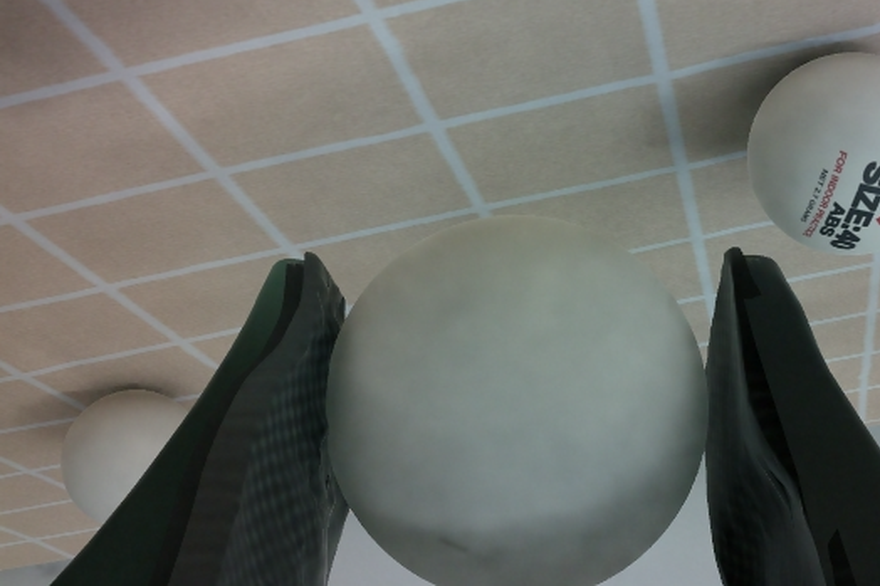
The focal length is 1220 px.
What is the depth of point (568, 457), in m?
0.11
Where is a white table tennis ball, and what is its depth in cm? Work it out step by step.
Position in the image: (516, 370)
Edge pixels: (325, 400), (708, 400)
Apparent size = 708 - 325 = 383 px
True size ≈ 3.7 cm
Distance = focal length · true size / apparent size = 1220 · 3.7 / 383 = 11.8 cm
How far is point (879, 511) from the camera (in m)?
0.10
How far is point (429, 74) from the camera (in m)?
0.24
